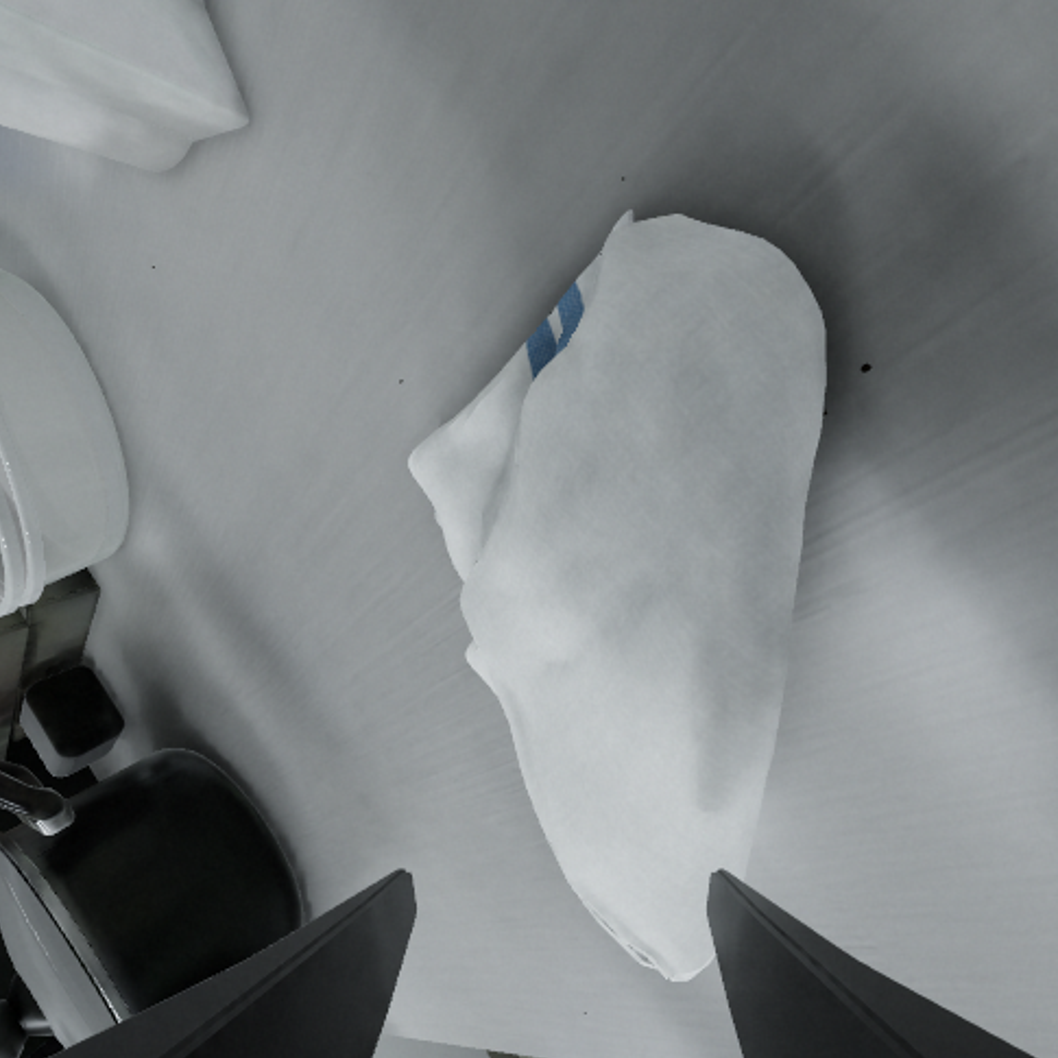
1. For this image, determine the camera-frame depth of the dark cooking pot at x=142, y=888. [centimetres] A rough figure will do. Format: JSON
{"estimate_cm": 32}
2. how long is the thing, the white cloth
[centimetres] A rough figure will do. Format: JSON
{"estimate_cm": 15}
